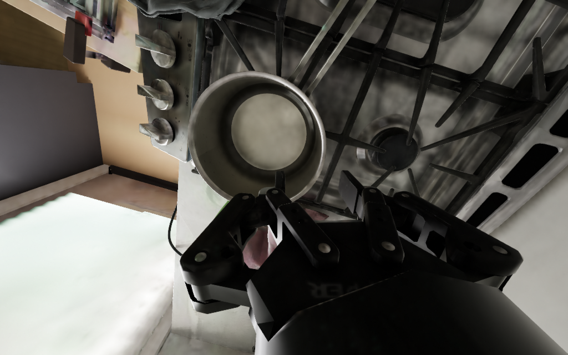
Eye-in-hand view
To center the gripper's aim on the steel pot seen at (244, 122), which vertical direction in the camera picture? up
Along the approach direction, how far must the gripper still advance to reach the steel pot seen at (244, 122)? Report lengths in centimetres. 17.2 centimetres
whats the distance to the range knob seen at (165, 92) from the gripper fingers
Report lengths in centimetres. 31.1 centimetres
How much space is there between your fingertips and pixel (460, 78)? Report lengths in centimetres. 32.0 centimetres
Relative to where the hand is now, is the steel pot seen at (244, 122) left or right? left
With depth held fixed, what translation aligns the gripper with pixel (171, 27)? Report lengths in centimetres. left 19.6 centimetres / up 16.9 centimetres
